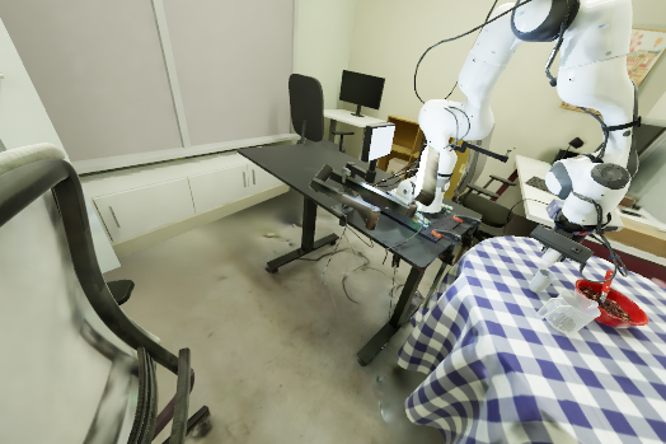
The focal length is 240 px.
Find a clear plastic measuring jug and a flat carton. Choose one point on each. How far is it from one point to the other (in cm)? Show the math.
Clear plastic measuring jug: pixel (572, 311), depth ≈ 57.2 cm
Flat carton: pixel (651, 238), depth ≈ 110.2 cm
Gap across the image ≈ 86.4 cm
Depth gap = 110.2 − 57.2 = 53.0 cm
Distance = √(gap across the image² + depth gap²) = √(86.4² + 53.0²) = 101.4 cm
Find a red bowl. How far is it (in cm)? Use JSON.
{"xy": [603, 318], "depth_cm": 63.7}
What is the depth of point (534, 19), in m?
0.495
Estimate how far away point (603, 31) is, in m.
0.470
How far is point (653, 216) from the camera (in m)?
1.514
